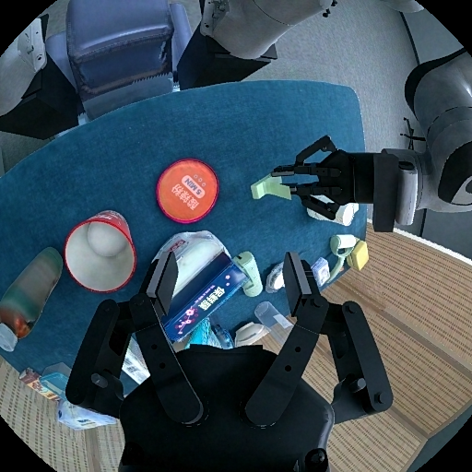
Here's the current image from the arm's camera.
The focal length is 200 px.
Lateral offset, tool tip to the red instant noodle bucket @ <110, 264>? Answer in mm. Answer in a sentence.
The off-center distance of the red instant noodle bucket @ <110, 264> from the gripper centerline is 221 mm to the left.
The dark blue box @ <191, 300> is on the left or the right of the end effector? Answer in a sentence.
The side of the gripper that the dark blue box @ <191, 300> is on is the left.
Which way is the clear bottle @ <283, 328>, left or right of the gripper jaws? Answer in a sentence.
Compared with the jaws, the clear bottle @ <283, 328> is off to the right.
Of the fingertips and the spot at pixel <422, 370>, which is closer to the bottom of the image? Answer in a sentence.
The spot at pixel <422, 370> is closer to the bottom edge than the fingertips.
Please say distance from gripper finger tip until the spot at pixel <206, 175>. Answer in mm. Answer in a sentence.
The straight-line distance between the gripper tips and the spot at pixel <206, 175> is 275 mm.
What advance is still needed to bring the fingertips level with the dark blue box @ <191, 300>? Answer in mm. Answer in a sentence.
For the fingertips to be even with the dark blue box @ <191, 300>, the arm must advance 69 mm.
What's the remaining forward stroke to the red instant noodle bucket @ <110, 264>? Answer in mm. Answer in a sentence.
The approach-axis offset between the TCP and the red instant noodle bucket @ <110, 264> is 126 mm.
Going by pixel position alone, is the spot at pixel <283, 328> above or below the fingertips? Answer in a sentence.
In the frame, the spot at pixel <283, 328> is below the fingertips.
